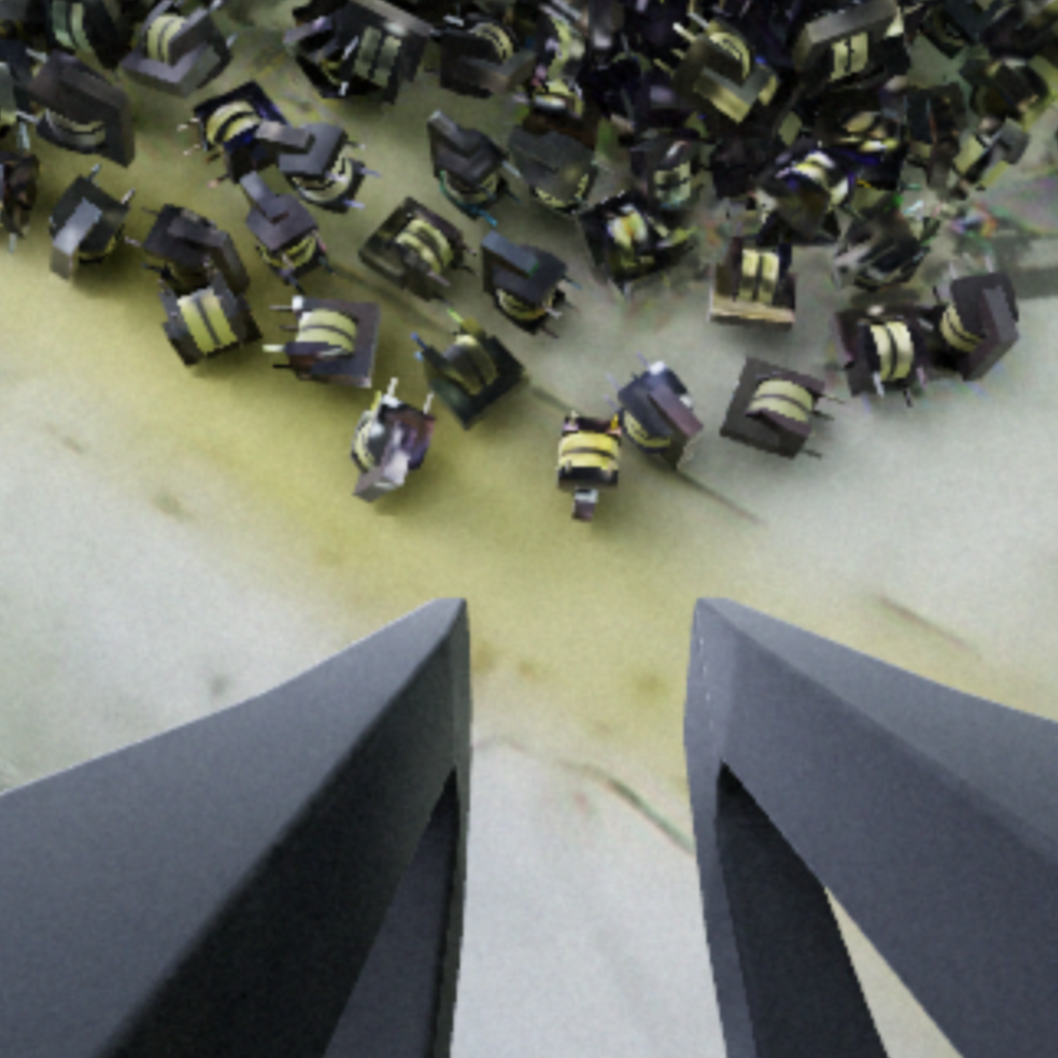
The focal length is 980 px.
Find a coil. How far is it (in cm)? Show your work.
Position in the image: (593, 445)
Edges: (583, 521), (592, 418)
Size in pixels = sqrt((592 - 583)^2 + (521 - 418)^2) = 103 px
Actual size: about 1.8 cm
Distance from the camera = focal length * actual size / size in pixels = 980 * 1.8 / 103 = 17.1 cm
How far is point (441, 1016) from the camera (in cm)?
6.3
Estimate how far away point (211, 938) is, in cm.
2.3
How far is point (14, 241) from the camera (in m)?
0.186
